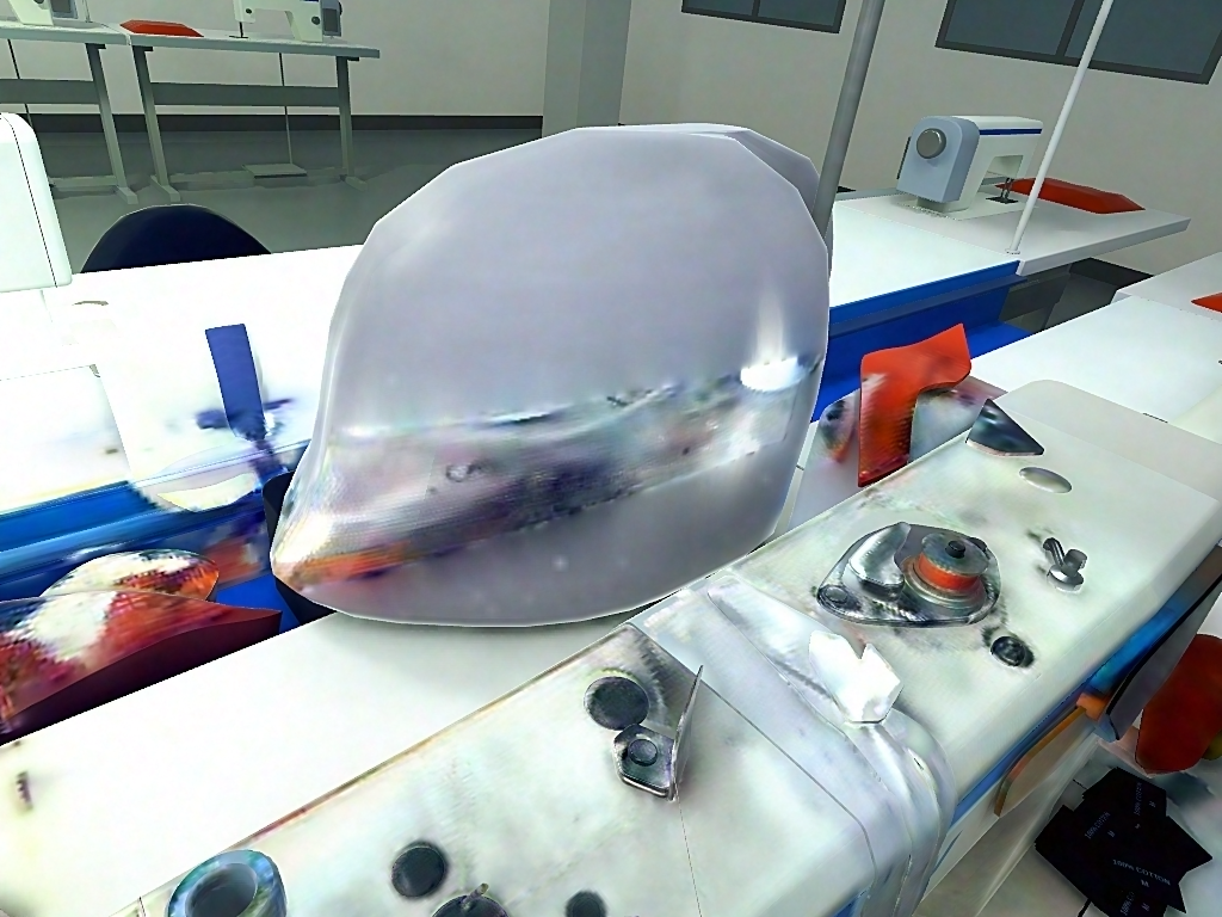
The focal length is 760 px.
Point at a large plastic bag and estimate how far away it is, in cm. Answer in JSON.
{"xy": [543, 362], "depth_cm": 44.3}
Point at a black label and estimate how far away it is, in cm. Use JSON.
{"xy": [1137, 792], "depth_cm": 46.4}
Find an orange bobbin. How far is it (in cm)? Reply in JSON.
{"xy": [968, 573], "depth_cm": 24.1}
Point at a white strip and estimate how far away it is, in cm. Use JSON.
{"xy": [739, 647], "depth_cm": 22.6}
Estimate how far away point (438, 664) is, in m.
0.50
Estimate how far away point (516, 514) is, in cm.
47.4
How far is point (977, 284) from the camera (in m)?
1.52
